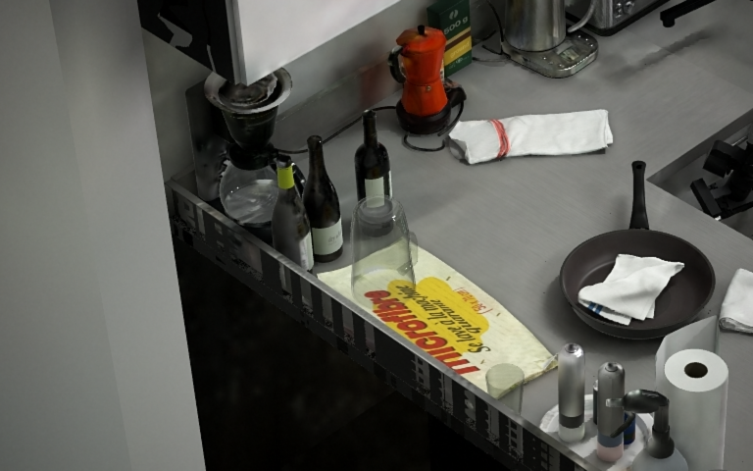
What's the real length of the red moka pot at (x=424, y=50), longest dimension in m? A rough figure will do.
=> 0.2m
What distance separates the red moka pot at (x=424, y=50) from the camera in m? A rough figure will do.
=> 4.8m
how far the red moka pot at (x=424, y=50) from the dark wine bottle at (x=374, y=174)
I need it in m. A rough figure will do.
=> 0.4m
